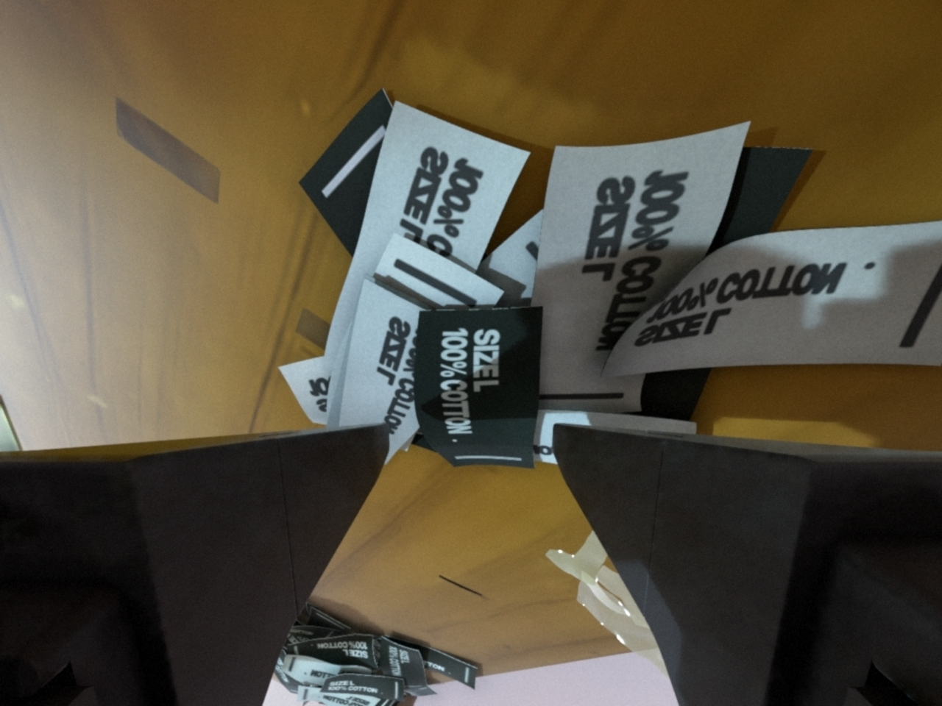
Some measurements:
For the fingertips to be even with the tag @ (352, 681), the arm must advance 6 in.
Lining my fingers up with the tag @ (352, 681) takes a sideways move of 5 in left.
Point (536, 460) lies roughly 2 in from the fingertips.
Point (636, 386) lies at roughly 4 in from the camera.
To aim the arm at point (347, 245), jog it 2 in left and 3 in up.
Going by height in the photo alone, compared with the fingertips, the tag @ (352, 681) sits lower.
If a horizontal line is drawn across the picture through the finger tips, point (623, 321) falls above it.
